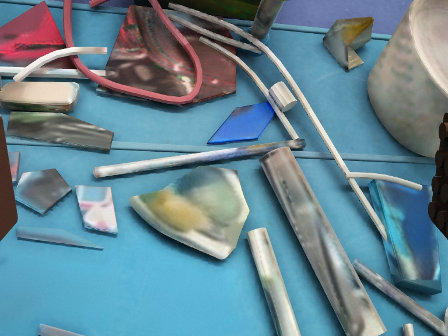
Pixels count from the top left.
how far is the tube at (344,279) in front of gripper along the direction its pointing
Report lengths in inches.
4.6 inches.

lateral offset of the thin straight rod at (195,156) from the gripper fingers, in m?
Left: 0.015 meters.

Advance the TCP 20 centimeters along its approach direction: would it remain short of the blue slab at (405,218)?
No.

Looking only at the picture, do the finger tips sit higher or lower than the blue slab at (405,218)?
Higher.

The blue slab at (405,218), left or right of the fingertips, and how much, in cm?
Right: 9.8 centimeters.

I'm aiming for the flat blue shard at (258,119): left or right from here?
Right.

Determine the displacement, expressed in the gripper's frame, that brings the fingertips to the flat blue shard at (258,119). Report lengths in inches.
Right: 0.8 inches, down: 1.6 inches and forward: 7.3 inches.

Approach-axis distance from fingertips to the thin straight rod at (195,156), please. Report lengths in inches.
6.2 inches.

